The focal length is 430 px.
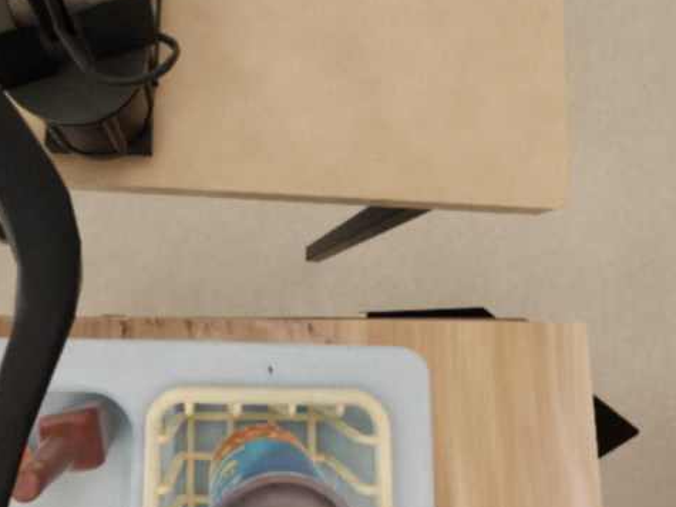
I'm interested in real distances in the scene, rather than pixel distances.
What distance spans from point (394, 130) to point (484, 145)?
7.7cm

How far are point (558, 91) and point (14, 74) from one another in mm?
439

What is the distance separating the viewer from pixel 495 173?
0.433 meters

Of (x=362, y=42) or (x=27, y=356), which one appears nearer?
(x=27, y=356)

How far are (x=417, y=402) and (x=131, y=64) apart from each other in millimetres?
263

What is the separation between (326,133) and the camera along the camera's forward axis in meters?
0.392

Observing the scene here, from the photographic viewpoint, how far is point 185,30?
36.6 cm

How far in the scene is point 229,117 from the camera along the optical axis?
0.367m

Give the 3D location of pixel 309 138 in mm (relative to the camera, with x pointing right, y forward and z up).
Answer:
(-29, 386, 97)

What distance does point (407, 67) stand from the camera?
424 millimetres

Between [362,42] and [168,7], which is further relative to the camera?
[362,42]

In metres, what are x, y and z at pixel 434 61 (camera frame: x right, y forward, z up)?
(0.073, 0.432, 0.165)

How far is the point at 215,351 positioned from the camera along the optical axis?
0.226 m

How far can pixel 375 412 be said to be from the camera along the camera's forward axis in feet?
0.789

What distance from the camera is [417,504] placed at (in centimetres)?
24.9

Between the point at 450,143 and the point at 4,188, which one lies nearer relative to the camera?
the point at 4,188

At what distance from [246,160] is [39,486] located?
0.284 meters
